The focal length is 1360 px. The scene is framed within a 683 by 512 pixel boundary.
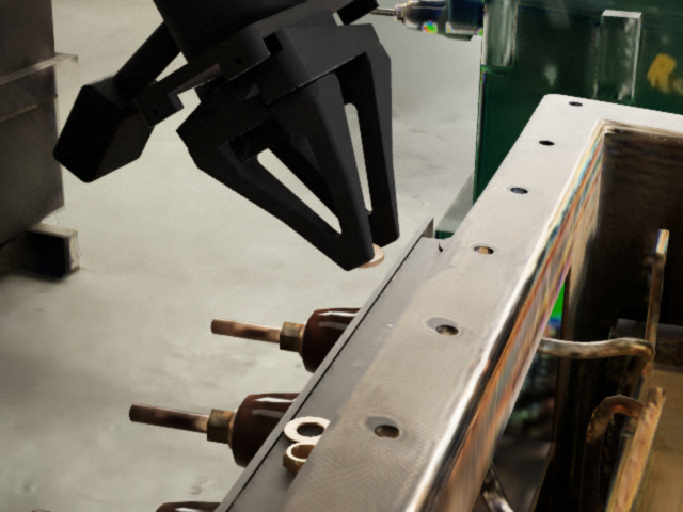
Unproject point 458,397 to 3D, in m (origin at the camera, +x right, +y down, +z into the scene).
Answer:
(0.045, 0.054, 0.520)

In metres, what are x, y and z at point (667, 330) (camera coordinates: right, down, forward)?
(0.214, 0.049, 0.894)

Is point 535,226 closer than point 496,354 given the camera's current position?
No

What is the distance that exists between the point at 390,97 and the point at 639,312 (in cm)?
40.6

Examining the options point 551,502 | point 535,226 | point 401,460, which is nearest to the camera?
point 401,460

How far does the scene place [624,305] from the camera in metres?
0.910

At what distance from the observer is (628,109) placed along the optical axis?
899 millimetres

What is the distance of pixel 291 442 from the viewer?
57.8 cm

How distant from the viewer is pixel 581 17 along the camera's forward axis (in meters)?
1.671

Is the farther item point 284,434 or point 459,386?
point 284,434

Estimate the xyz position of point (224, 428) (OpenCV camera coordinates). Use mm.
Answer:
(-59, 87, 690)

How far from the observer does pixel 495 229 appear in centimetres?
68.2

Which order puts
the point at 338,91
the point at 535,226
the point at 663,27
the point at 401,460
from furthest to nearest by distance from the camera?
the point at 663,27, the point at 535,226, the point at 338,91, the point at 401,460

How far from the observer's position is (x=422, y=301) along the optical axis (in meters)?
0.597

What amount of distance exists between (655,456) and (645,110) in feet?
0.813

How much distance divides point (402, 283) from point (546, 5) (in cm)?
101.6

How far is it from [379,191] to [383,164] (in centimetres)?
1.2

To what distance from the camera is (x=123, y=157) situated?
1.976 ft

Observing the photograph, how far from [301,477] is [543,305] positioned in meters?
0.253

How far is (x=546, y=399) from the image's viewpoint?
32.12 inches

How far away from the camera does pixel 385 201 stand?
1.838ft

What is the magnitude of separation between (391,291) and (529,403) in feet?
0.470

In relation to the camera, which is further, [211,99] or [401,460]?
[211,99]
